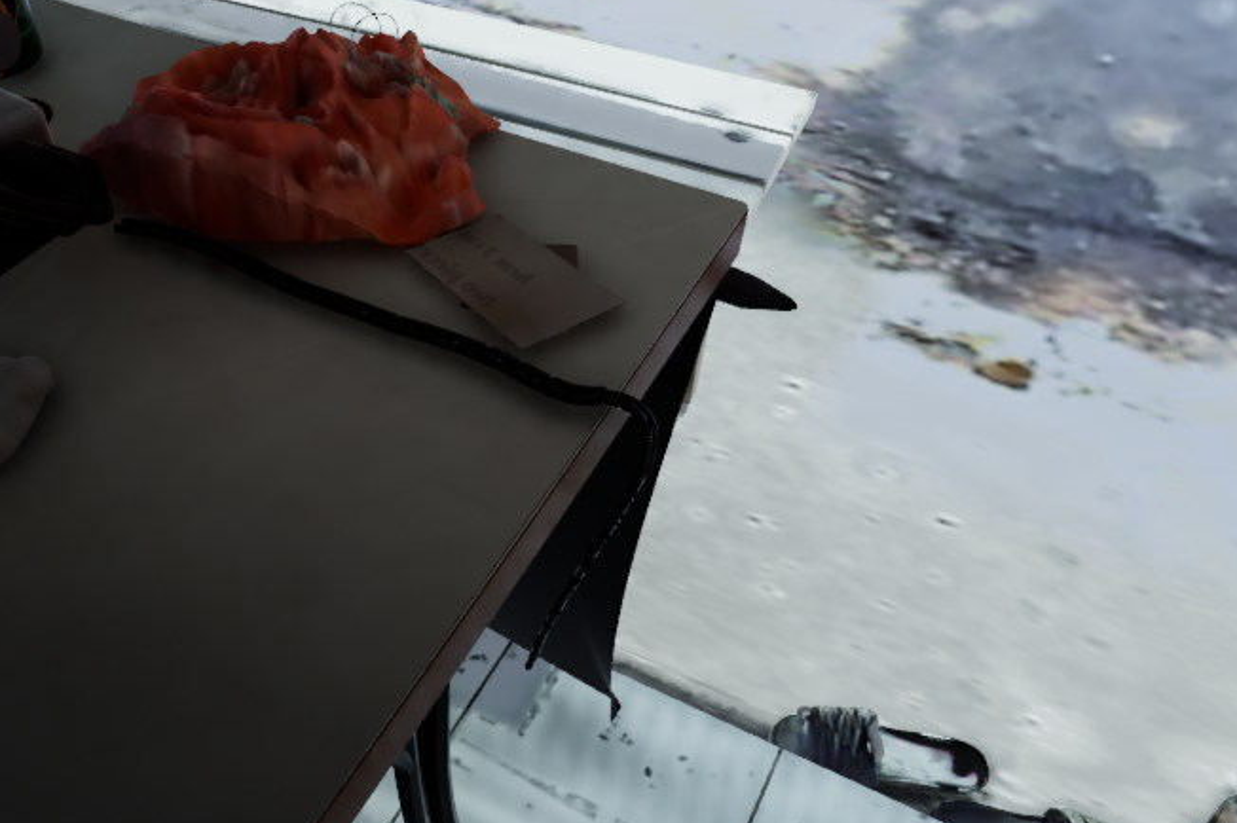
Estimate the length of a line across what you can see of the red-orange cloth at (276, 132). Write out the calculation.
Real size ≈ 12.0 cm
Edges: (106, 124), (468, 142)
Size in pixels = √((468 − 106)² + (142 − 124)²) = 362 px
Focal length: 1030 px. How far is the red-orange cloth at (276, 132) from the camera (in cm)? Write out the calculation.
Depth = focal length × real size ÷ size in pixels = 1030 × 12.0 ÷ 362 = 34.1 cm
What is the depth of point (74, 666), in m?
0.23
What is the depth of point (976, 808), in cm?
109.6
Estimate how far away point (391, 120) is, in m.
0.34
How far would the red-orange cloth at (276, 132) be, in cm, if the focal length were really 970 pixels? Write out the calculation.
Depth = focal length × real size ÷ size in pixels = 970 × 12.0 ÷ 362 = 32.2 cm
